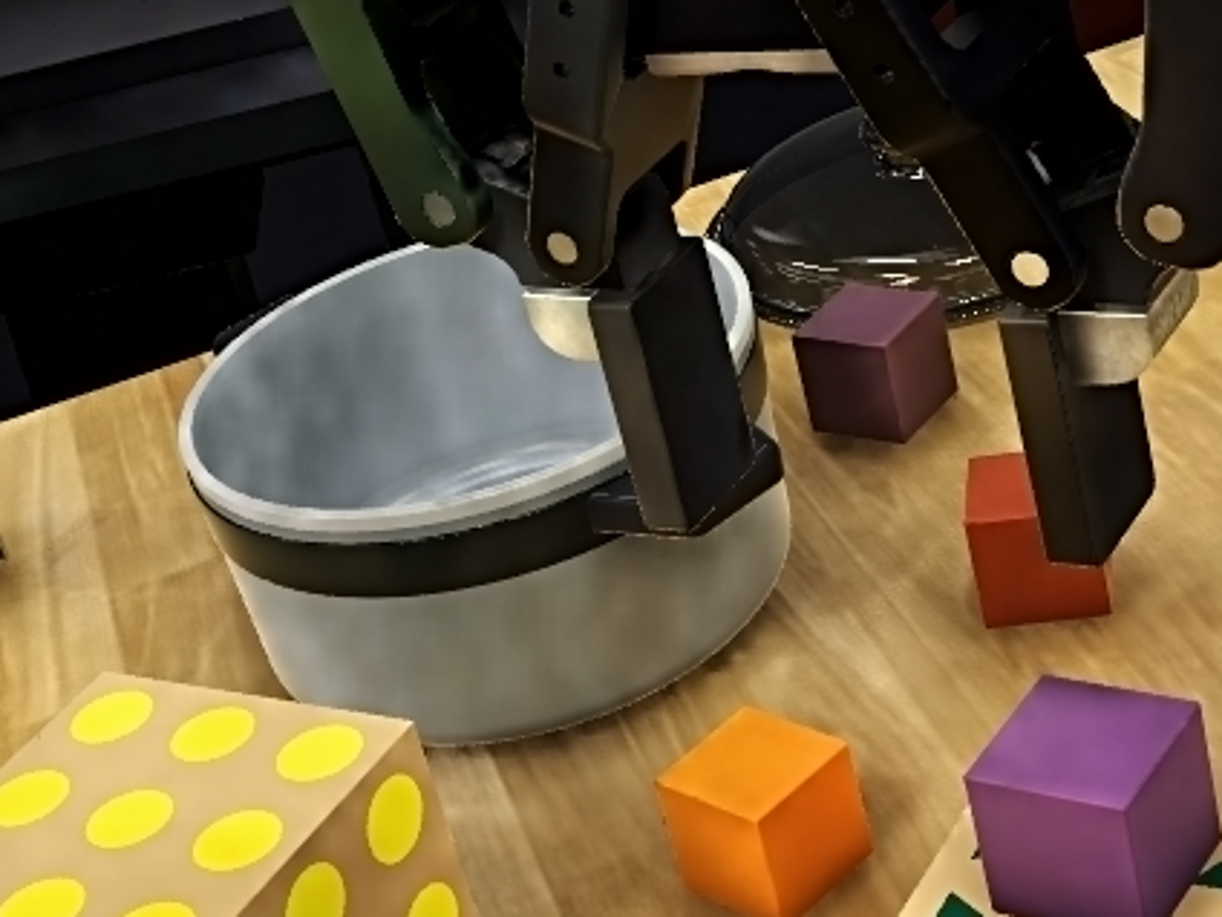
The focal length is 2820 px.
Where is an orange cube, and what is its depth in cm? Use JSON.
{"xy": [785, 791], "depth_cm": 49.6}
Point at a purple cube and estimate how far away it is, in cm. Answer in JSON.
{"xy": [1093, 826], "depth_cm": 38.9}
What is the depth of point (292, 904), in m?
0.440
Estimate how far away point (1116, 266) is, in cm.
33.6
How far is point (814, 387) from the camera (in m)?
0.646
